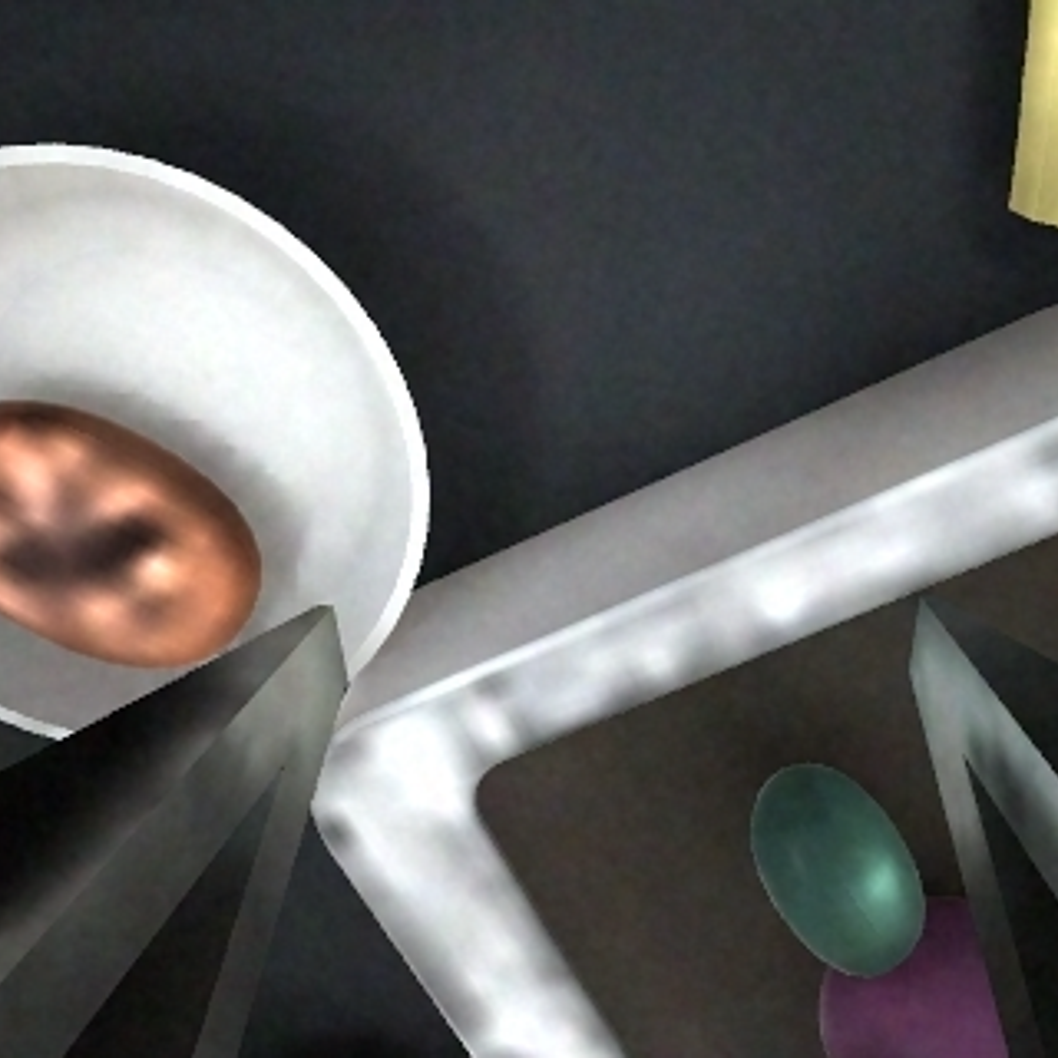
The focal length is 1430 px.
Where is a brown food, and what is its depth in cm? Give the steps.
Position in the image: (90, 514)
Endpoints: (37, 637), (139, 433)
Span in the image = sqrt((139 - 37)^2 + (637 - 433)^2) = 228 px
Actual span ≈ 3.8 cm
Depth = focal length * actual span / span in the image = 1430 * 3.8 / 228 = 23.8 cm
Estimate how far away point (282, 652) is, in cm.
12.5
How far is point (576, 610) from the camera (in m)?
0.215
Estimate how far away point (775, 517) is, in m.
0.211
